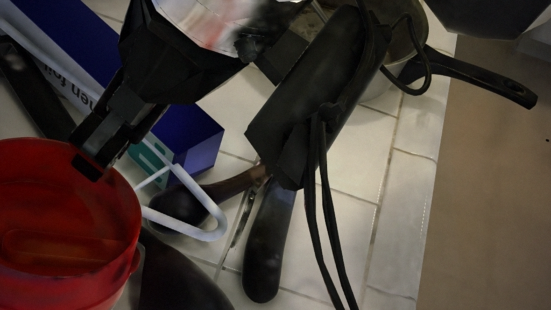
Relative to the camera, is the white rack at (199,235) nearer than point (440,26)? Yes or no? Yes
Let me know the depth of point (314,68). 53.4 cm
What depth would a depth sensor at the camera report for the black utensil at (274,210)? 73.7 cm
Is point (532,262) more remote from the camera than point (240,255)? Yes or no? Yes
